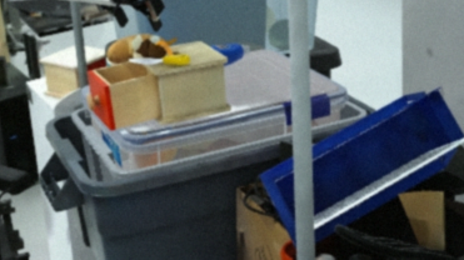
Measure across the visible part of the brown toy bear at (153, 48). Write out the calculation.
Real span ≈ 6.5 cm
Opposite edges: (137, 49), (169, 48)
Span in pixels = √((169 - 137)² + (49 - 48)²) = 32 px
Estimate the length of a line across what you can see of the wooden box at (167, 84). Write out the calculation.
Real span ≈ 26.3 cm
Opposite edges: (87, 101), (223, 74)
Span in pixels = √((223 - 87)² + (101 - 74)²) = 139 px
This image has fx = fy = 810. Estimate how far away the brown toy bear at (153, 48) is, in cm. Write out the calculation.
Depth = focal length · real span / span in pixels = 810 · 6.5 / 32 = 164.5 cm
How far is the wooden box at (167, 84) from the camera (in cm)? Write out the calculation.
Depth = focal length · real span / span in pixels = 810 · 26.3 / 139 = 153.3 cm
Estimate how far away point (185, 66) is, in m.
1.540
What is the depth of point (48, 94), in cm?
244.8
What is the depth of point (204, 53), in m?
1.617
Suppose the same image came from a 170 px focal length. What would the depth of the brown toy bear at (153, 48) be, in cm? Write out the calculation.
Depth = focal length · real span / span in pixels = 170 · 6.5 / 32 = 34.5 cm
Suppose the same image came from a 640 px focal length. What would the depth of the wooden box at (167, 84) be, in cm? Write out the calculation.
Depth = focal length · real span / span in pixels = 640 · 26.3 / 139 = 121.1 cm
